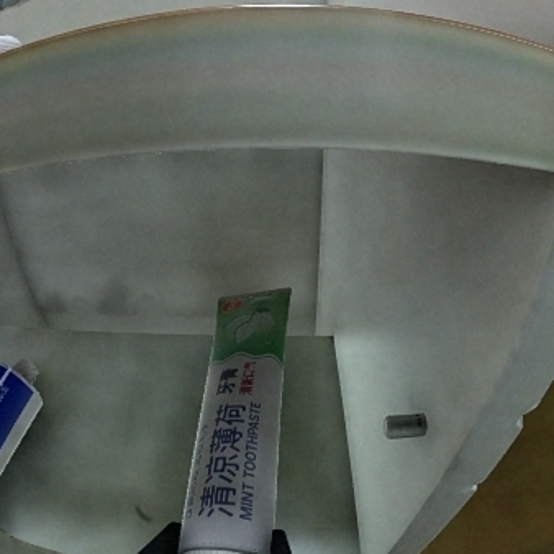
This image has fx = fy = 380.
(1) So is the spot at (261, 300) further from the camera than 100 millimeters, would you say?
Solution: Yes.
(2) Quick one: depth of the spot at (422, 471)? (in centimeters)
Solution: Approximately 6.5 centimeters.
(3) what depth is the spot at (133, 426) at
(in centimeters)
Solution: Approximately 16.5 centimeters.
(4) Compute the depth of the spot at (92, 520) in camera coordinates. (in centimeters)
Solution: Approximately 12.1 centimeters.
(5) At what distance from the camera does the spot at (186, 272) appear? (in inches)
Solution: Approximately 13.2 inches.
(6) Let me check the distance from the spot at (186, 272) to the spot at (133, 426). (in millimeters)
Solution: Approximately 186 millimeters.
